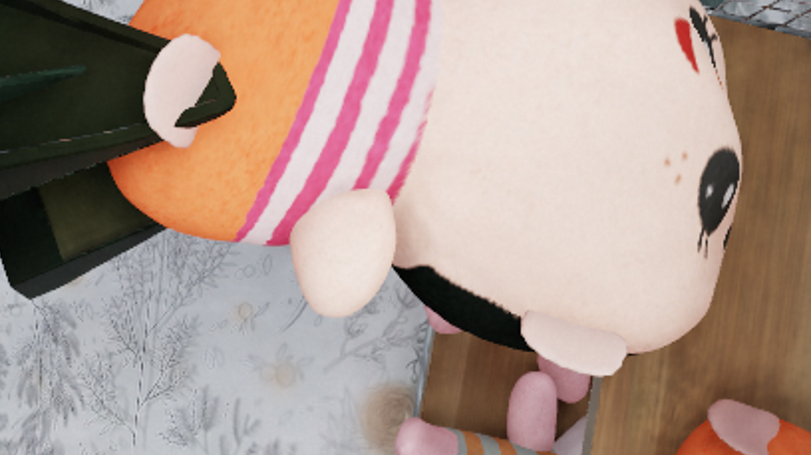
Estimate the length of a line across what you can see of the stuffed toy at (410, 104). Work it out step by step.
Physical size ≈ 14.2 cm
Opposite edges: (163, 49), (741, 179)
Apparent size = √((741 − 163)² + (179 − 49)²) = 592 px
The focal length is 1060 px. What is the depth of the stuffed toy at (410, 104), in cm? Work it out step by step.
Depth = focal length × physical size / apparent size = 1060 × 14.2 / 592 = 25.4 cm
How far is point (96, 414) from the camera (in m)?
0.588
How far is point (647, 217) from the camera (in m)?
0.252
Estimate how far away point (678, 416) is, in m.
0.362
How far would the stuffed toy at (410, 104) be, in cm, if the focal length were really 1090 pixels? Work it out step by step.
Depth = focal length × physical size / apparent size = 1090 × 14.2 / 592 = 26.1 cm
